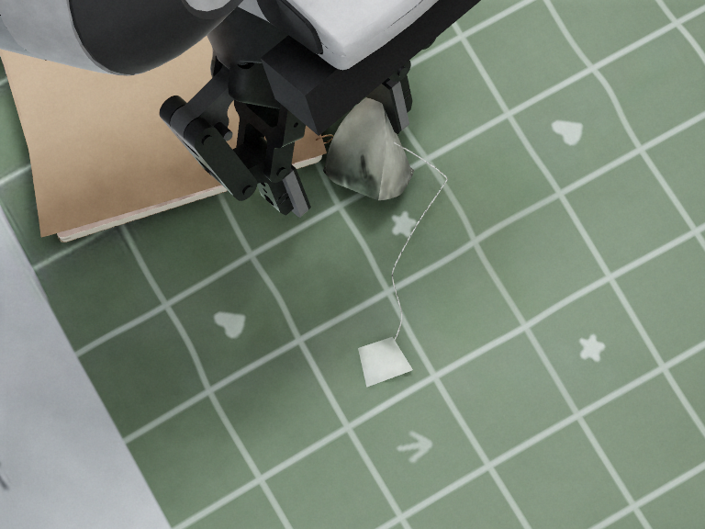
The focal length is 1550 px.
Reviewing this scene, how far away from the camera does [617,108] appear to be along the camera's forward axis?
0.759 m

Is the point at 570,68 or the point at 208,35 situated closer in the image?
the point at 208,35

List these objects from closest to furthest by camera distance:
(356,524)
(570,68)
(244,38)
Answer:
(244,38) → (356,524) → (570,68)

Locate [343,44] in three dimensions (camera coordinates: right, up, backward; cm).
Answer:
(-0.3, 7.5, -52.6)

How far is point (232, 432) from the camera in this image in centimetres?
72.3

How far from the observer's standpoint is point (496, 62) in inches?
30.16

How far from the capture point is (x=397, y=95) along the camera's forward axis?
71.0cm

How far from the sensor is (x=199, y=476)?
718 millimetres

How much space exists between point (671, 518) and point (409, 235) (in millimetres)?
180

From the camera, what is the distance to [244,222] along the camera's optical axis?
2.453 feet

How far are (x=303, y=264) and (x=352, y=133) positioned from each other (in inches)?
2.62

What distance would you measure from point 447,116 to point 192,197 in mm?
131

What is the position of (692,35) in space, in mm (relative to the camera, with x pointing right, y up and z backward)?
(169, 114, -768)

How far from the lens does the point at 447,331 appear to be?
73.3 cm

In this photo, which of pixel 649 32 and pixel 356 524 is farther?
pixel 649 32

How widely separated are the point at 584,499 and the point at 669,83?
20.9 centimetres

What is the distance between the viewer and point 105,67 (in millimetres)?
456
